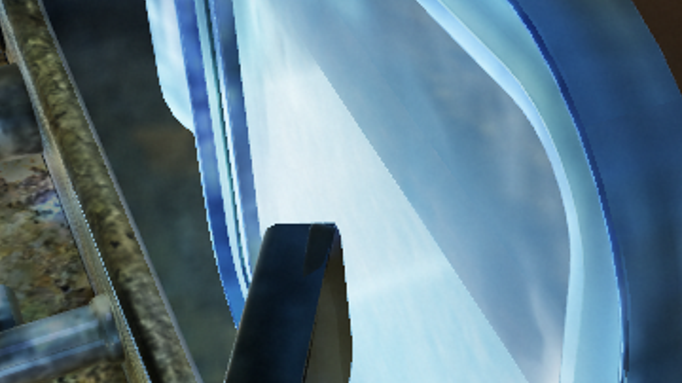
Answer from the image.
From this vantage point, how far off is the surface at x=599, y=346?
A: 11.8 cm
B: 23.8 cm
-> A
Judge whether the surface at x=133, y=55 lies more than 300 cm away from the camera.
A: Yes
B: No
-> B
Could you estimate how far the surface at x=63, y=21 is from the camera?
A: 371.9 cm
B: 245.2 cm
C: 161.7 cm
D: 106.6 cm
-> D
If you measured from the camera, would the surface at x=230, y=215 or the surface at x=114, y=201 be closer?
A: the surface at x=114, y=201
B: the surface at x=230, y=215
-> B
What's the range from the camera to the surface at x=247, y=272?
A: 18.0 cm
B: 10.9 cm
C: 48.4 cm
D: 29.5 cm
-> D
